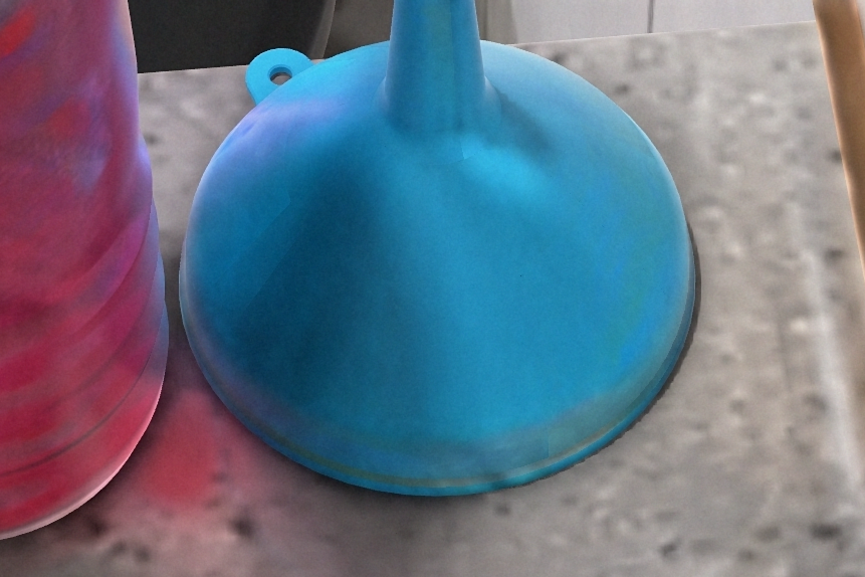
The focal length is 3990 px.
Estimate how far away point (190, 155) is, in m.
0.61
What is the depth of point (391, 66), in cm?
55.4
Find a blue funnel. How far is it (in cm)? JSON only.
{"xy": [481, 230], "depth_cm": 56.4}
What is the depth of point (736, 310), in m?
0.60
